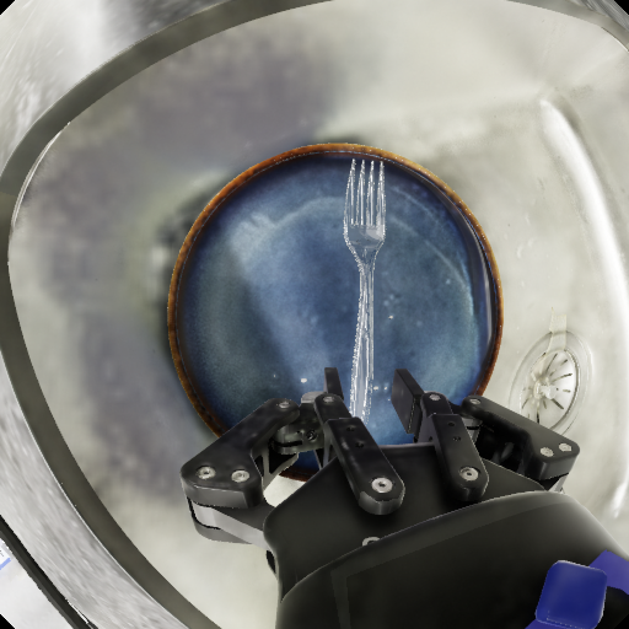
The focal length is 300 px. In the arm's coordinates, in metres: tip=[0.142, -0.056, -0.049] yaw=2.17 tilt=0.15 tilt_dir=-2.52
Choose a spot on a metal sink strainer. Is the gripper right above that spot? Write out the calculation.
Metal sink strainer: pixel (553, 376)
Where the gripper would land: (361, 379)
Gap right in the picture ≈ 0.207 m
Gap up in the picture ≈ -0.018 m
Picture right, in the arm's axes = (cos(yaw), sin(yaw)) = (cos(2.17), sin(2.17)) = (-0.564, 0.826)
Picture up, in the arm's axes = (-sin(yaw), cos(yaw)) = (-0.826, -0.564)
Move = gap right * picture right + gap up * picture up = 0.207 * (-0.564, 0.826) + (-0.018) * (-0.826, -0.564) = (-0.102, 0.181) m
Target = tip + move = (0.142, -0.056) + (-0.102, 0.181) = (0.040, 0.125) m
Length of the move = sqrt((-0.102)^2 + 0.181^2) = 0.208 m
Lined up (within 0.02 m)? 0.208 >= 0.02, so no
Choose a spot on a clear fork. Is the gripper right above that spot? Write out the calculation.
Clear fork: pixel (370, 242)
Where the gripper would land: (361, 379)
Gap right in the picture ≈ 0.004 m
Gap up in the picture ≈ 0.084 m
Picture right, in the arm's axes = (cos(yaw), sin(yaw)) = (cos(2.17), sin(2.17)) = (-0.564, 0.826)
Picture up, in the arm's axes = (-sin(yaw), cos(yaw)) = (-0.826, -0.564)
Move = gap right * picture right + gap up * picture up = 0.004 * (-0.564, 0.826) + 0.084 * (-0.826, -0.564) = (-0.072, -0.044) m
Target = tip + move = (0.142, -0.056) + (-0.072, -0.044) = (0.070, -0.100) m
Length of the move = sqrt((-0.072)^2 + (-0.044)^2) = 0.084 m
Lined up (within 0.02 m)? 0.084 >= 0.02, so no
